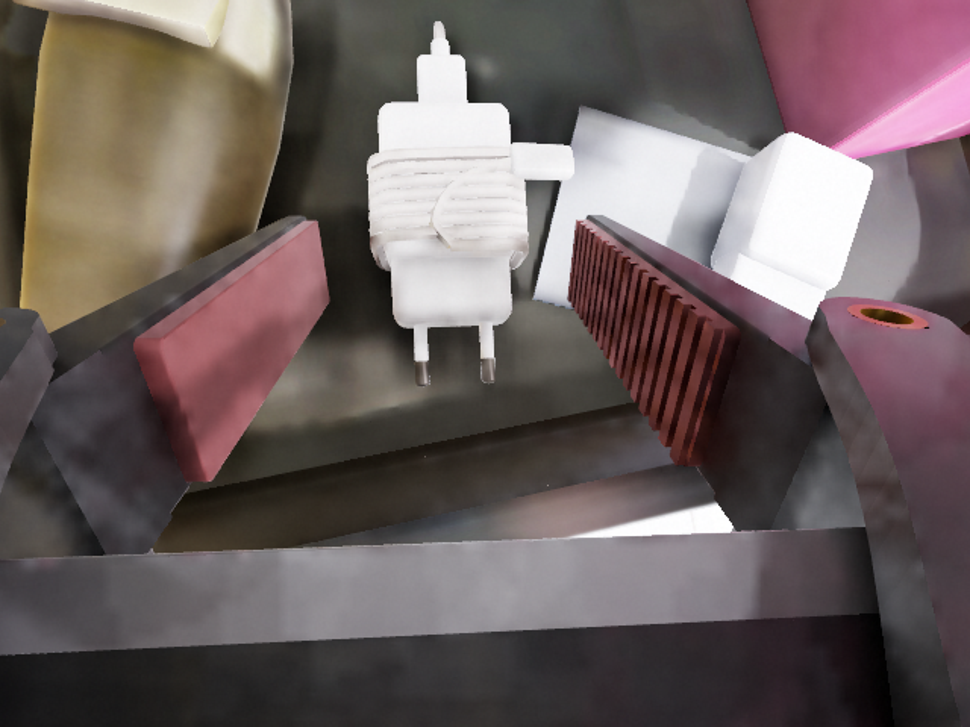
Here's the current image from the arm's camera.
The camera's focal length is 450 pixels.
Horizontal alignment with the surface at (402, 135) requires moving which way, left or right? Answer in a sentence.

For alignment with the surface at (402, 135), the direction of travel is left.

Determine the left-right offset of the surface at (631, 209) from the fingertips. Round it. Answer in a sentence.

I need to move sideways to line up with the surface at (631, 209), and the move is 2 in right.

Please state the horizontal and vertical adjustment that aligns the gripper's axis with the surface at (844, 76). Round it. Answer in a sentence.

In its own frame, the gripper should go toward the surface at (844, 76) by 5 in right and 2 in up.

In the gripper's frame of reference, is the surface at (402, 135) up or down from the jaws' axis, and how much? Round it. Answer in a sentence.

Relative to where the jaws point in the wrist view, the surface at (402, 135) is 1 in up.

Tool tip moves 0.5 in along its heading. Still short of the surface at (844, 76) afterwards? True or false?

True.

